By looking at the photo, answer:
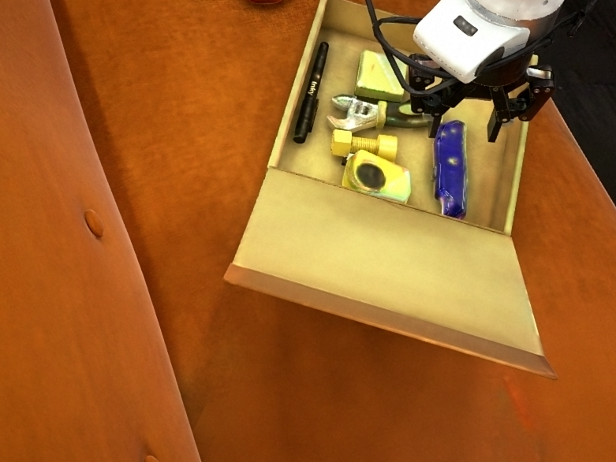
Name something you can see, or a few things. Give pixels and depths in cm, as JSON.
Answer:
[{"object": "black capped marker", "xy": [304, 117], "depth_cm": 112.6}, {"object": "blue utility knife", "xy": [452, 132], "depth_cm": 114.1}, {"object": "stubby wrench", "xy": [358, 113], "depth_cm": 114.0}]

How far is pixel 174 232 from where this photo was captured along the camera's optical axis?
1.066 m

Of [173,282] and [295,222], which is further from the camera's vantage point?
[173,282]

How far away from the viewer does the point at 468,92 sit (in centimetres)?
100.8

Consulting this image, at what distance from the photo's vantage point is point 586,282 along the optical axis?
110.6 centimetres

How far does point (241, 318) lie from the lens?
1027mm

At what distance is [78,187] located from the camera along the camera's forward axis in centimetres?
81.4

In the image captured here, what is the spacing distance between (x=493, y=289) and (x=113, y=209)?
32.4 centimetres

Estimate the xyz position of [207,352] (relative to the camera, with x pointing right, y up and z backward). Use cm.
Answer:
(-9.4, -11.3, -101.0)

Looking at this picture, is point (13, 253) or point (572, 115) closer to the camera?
point (13, 253)

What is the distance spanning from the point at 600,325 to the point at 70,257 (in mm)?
578

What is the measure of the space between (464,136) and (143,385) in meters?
0.515

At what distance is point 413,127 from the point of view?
1153 millimetres

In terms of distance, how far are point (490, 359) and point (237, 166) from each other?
1.366 feet

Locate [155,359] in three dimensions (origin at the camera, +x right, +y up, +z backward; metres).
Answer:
(-0.113, -0.096, -0.809)

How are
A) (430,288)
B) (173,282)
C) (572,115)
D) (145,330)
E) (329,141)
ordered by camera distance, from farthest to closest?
(572,115) → (329,141) → (173,282) → (430,288) → (145,330)

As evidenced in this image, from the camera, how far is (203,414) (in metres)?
0.983

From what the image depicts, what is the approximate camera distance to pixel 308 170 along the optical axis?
111.1cm
